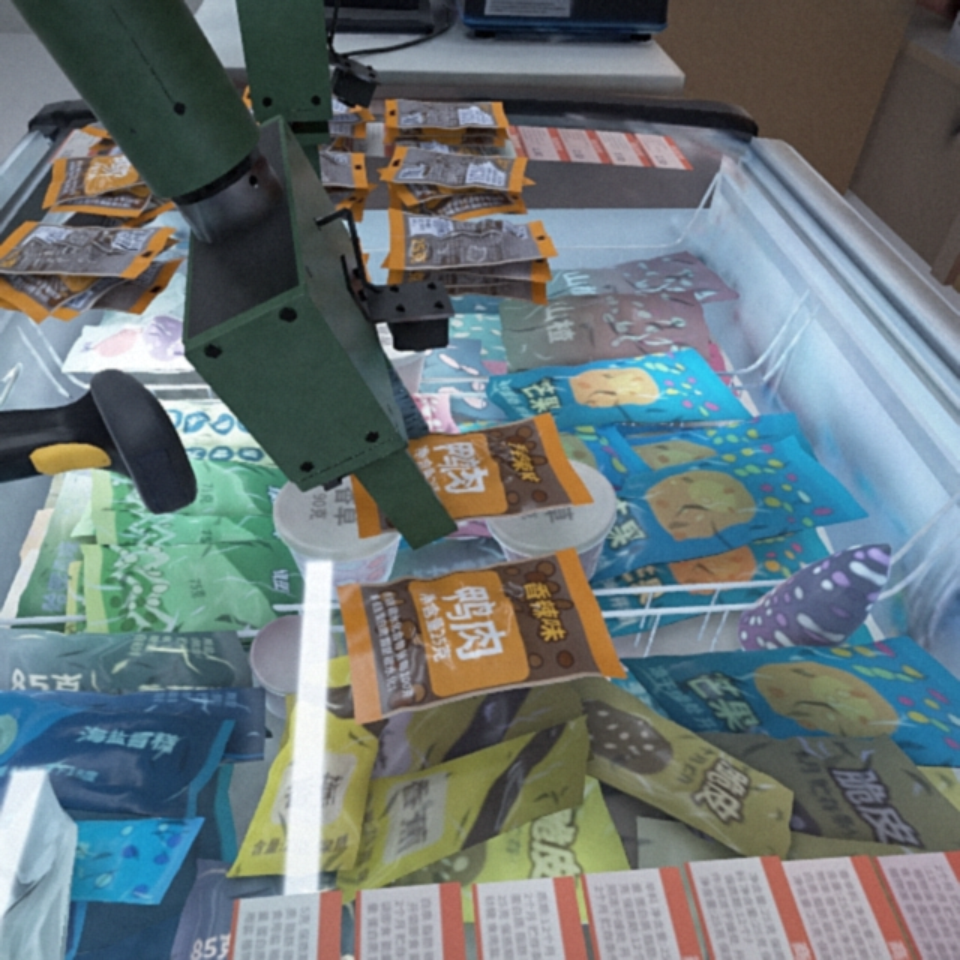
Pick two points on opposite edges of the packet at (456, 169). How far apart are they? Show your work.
Physical size ≈ 11.3 cm
Edges: (390, 163), (523, 176)
Size in pixels = √((523 − 390)² + (176 − 163)²) = 134 px
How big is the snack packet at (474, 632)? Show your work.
Physical size ≈ 11.4 cm
Edges: (348, 654), (601, 612)
Size in pixels = √((601 − 348)² + (654 − 612)²) = 256 px
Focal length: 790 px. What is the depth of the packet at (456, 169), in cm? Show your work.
Depth = focal length × physical size / size in pixels = 790 × 11.3 / 134 = 66.6 cm
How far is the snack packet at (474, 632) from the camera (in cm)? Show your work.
Depth = focal length × physical size / size in pixels = 790 × 11.4 / 256 = 35.2 cm
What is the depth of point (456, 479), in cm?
39.5
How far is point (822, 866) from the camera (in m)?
0.286
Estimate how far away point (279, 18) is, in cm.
39.5
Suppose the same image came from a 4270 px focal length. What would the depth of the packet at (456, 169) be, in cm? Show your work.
Depth = focal length × physical size / size in pixels = 4270 × 11.3 / 134 = 360.1 cm
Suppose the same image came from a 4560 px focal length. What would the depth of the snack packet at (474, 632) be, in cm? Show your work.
Depth = focal length × physical size / size in pixels = 4560 × 11.4 / 256 = 203.1 cm
